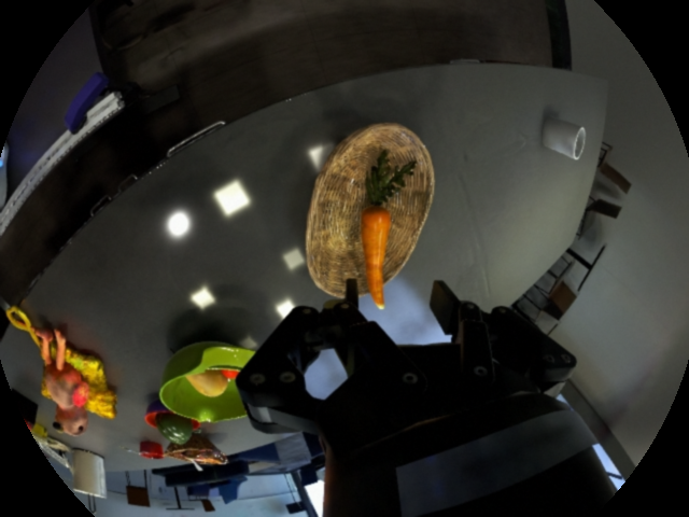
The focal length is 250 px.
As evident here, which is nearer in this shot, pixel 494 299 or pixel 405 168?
pixel 405 168

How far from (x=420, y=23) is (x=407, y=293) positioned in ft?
4.714

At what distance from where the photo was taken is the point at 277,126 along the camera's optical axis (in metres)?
0.229

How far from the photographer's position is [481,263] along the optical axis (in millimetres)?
574

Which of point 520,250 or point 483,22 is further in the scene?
point 483,22

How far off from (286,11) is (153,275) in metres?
1.173

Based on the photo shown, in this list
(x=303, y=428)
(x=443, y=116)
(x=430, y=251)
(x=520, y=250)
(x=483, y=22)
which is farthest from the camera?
(x=483, y=22)

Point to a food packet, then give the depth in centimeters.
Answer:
[207,456], 50.1 centimeters

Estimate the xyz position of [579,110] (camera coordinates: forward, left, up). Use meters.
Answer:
(0.419, -0.740, 0.466)

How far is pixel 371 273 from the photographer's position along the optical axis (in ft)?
1.056

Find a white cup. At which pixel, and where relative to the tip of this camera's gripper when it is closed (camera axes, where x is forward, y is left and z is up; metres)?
(571, 137), offset (0.159, -0.459, 0.286)

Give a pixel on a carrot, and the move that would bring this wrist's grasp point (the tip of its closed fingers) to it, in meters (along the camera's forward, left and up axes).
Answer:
[374, 264], offset (0.147, -0.003, 0.014)

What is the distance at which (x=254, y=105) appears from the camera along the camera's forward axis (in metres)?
0.894

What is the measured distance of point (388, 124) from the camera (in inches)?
8.50

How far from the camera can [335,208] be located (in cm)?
31.1

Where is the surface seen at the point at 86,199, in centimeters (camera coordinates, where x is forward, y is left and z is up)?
(71.5, 127.1, 28.9)

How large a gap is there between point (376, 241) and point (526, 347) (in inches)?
9.03

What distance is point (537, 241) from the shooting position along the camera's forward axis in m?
0.705

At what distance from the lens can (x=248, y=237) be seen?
289mm

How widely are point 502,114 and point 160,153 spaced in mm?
1227
